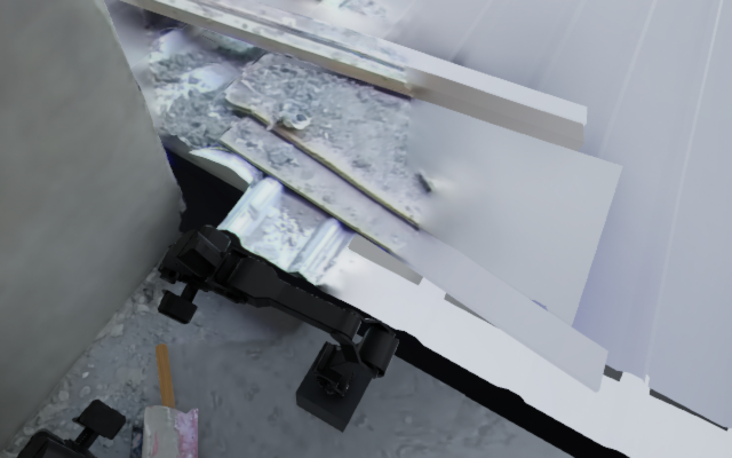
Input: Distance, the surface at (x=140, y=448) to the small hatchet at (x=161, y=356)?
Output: 22 centimetres.
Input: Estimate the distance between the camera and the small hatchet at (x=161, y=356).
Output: 138 centimetres.
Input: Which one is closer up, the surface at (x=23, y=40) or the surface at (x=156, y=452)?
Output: The surface at (x=23, y=40).
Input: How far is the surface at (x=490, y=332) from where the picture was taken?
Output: 120 centimetres.
